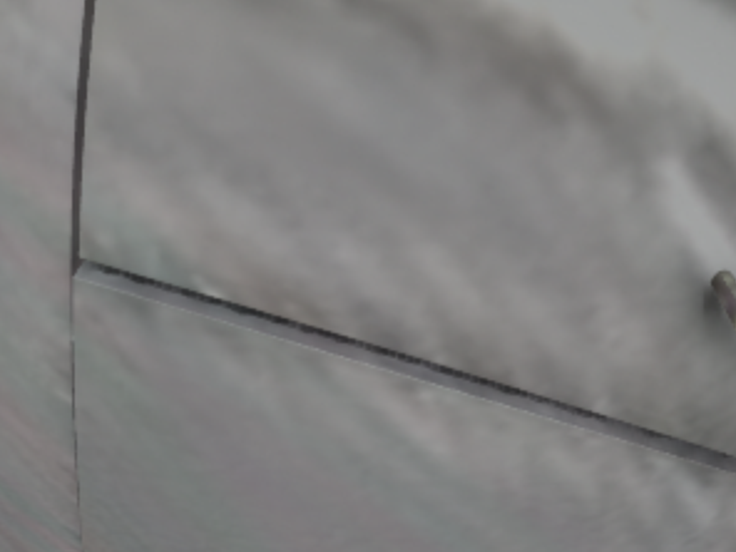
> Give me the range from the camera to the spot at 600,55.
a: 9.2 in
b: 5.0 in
b: 5.0 in
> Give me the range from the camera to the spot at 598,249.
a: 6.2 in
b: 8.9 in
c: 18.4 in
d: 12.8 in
a: 6.2 in
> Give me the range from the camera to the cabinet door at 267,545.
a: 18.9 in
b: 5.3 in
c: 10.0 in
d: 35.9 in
c: 10.0 in
